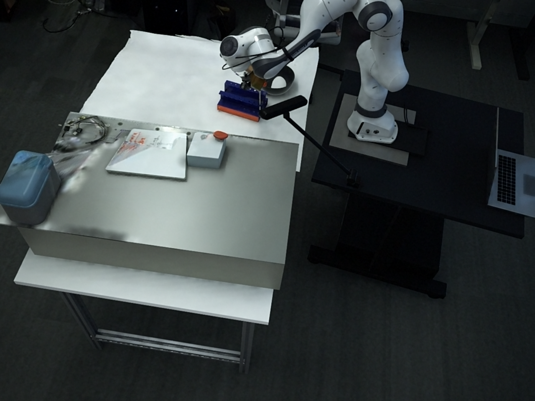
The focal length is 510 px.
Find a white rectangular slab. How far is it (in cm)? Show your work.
Pixel: (161, 155)
Edges: (117, 150), (186, 157)
Apparent size = √((186 - 117)² + (157 - 150)²) = 69 px
True size ≈ 23.9 cm
Distance from the camera = focal length · true size / apparent size = 510 · 23.9 / 69 = 176.7 cm
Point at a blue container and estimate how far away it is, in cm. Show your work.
Pixel: (21, 186)
Edges: (14, 221), (43, 154)
Apparent size = √((43 - 14)² + (221 - 154)²) = 73 px
True size ≈ 23.0 cm
Distance from the camera = focal length · true size / apparent size = 510 · 23.0 / 73 = 160.7 cm
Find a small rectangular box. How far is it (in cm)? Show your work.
Pixel: (206, 152)
Edges: (202, 167), (210, 132)
Apparent size = √((210 - 202)² + (167 - 132)²) = 36 px
True size ≈ 12.6 cm
Distance from the camera = focal length · true size / apparent size = 510 · 12.6 / 36 = 178.5 cm
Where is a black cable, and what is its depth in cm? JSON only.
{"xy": [79, 129], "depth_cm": 181.4}
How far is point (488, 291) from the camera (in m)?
2.782
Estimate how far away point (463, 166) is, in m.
2.195
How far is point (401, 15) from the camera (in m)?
1.761
